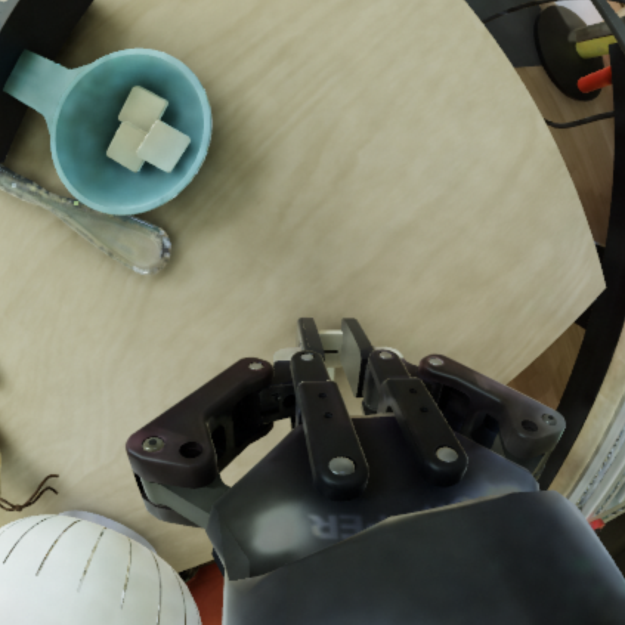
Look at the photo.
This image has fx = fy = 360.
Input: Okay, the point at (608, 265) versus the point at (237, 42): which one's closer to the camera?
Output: the point at (237, 42)
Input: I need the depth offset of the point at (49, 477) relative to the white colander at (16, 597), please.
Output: about 10.5 cm
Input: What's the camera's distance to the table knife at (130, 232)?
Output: about 15.6 cm
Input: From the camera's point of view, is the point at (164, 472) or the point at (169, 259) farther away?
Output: the point at (169, 259)
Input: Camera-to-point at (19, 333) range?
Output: about 17.2 cm
